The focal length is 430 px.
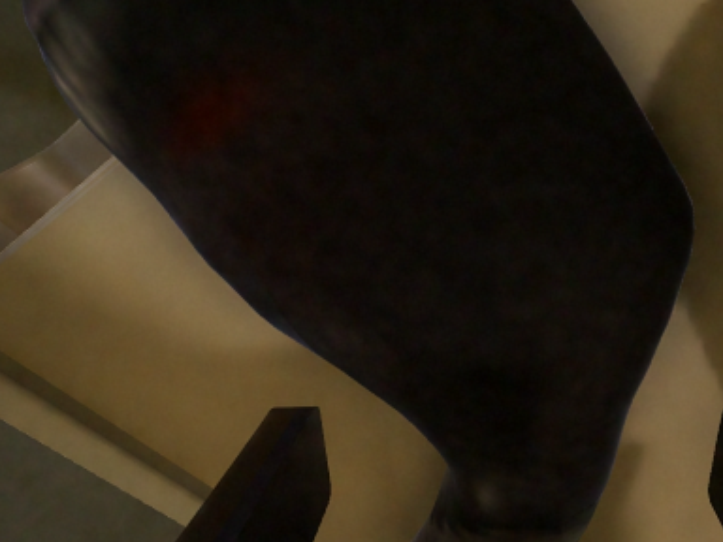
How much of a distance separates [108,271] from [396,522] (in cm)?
11.6

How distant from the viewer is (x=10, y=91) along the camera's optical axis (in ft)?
1.014

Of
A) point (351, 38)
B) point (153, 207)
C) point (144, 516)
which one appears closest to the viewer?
point (351, 38)

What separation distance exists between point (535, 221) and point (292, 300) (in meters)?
0.041

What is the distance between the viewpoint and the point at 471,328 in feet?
0.205

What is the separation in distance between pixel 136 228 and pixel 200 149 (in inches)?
1.93

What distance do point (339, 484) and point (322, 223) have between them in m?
0.113

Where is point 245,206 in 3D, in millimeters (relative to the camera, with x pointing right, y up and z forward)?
(-14, 10, 72)

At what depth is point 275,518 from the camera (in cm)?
7.2

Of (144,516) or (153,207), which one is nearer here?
(153,207)

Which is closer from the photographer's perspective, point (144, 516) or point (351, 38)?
point (351, 38)

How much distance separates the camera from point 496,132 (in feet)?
0.184

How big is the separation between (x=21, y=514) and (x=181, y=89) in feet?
0.767

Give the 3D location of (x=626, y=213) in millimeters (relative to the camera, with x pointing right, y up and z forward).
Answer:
(39, 9, 55)

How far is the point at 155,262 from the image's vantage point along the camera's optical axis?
11.8 centimetres

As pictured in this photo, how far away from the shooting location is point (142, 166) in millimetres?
86

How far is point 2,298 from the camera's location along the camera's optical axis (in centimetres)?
13.8

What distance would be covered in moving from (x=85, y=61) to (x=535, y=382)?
79 mm

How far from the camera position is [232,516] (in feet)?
0.215

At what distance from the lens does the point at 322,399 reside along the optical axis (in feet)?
0.429

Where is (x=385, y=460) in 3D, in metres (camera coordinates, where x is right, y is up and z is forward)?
(0.011, -0.057, 0.139)

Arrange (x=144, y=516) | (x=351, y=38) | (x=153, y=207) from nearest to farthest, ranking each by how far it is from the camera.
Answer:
(x=351, y=38) < (x=153, y=207) < (x=144, y=516)
